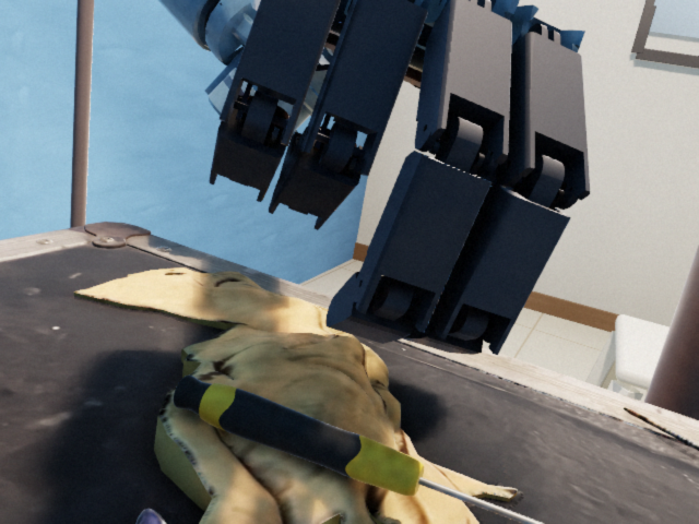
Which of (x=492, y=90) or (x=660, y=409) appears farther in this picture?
(x=660, y=409)

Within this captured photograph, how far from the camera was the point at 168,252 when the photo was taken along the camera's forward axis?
452 millimetres

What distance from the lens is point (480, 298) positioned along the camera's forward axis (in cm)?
17.9

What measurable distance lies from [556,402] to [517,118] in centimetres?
20.3

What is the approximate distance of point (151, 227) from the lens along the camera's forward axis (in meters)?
1.624

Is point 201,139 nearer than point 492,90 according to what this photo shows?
No

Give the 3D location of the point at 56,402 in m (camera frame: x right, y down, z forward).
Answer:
(-0.121, 0.058, 0.259)

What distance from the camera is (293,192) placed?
21.4 cm

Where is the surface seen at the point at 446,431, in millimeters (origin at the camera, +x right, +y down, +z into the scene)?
(44, 78, 288)

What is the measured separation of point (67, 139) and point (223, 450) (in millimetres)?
1262

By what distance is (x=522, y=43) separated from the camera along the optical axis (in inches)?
7.45

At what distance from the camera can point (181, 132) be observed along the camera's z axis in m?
1.629

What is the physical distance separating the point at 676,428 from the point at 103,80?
4.377ft

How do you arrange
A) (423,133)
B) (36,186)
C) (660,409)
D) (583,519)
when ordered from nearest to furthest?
1. (423,133)
2. (583,519)
3. (660,409)
4. (36,186)

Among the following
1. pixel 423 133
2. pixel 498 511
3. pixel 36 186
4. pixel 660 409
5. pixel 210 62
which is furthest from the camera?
pixel 210 62

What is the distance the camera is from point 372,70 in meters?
0.183

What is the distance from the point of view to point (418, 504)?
0.226 m

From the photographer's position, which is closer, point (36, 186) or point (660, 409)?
point (660, 409)

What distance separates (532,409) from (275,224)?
75.85 inches

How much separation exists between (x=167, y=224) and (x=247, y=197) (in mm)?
368

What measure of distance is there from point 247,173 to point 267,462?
10.2 centimetres

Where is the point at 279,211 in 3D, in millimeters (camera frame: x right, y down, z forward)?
(-247, -178, 2199)

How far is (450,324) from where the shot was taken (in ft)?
0.594
